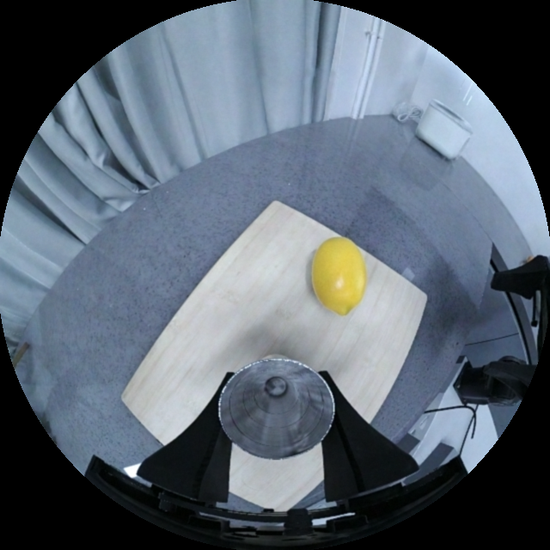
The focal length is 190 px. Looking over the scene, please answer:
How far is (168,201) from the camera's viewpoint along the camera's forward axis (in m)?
0.307

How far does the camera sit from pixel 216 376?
185 millimetres

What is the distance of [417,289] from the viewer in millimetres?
222

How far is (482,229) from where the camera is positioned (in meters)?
0.305

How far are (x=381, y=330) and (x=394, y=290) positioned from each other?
0.059 metres

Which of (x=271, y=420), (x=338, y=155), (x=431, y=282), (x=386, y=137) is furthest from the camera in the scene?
(x=386, y=137)

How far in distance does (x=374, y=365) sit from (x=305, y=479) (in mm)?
168

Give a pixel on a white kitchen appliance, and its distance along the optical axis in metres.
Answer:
(439,136), 0.375 metres

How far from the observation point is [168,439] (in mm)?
148

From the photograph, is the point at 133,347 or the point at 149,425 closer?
the point at 149,425

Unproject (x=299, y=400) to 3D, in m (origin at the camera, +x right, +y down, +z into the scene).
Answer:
(0.014, 0.070, 0.091)

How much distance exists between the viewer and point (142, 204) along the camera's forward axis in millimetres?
309

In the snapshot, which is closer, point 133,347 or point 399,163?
point 133,347

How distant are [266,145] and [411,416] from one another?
0.579 meters

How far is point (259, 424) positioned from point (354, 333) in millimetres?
162

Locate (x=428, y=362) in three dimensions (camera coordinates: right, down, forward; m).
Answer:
(0.229, 0.130, 0.199)

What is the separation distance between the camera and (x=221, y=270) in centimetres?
23.4

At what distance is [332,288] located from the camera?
168 mm

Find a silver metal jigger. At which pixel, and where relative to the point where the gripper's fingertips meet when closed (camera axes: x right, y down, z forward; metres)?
(284, 407), offset (0.005, 0.018, -0.004)

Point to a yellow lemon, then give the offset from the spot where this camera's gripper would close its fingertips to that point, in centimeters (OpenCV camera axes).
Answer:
(329, 285), offset (4.9, -5.1, 7.0)
